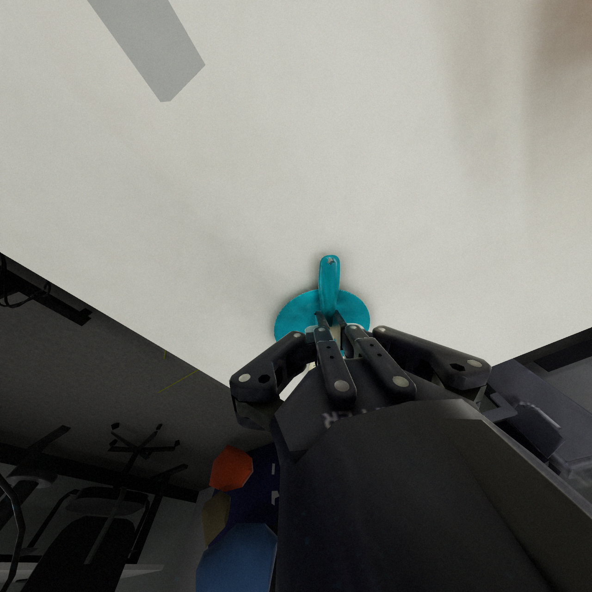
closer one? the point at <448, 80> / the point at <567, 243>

the point at <448, 80>

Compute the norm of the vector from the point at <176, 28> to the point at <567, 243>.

approx. 325mm

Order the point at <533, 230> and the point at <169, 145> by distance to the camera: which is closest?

the point at <169, 145>

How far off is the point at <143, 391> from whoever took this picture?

approx. 1468mm

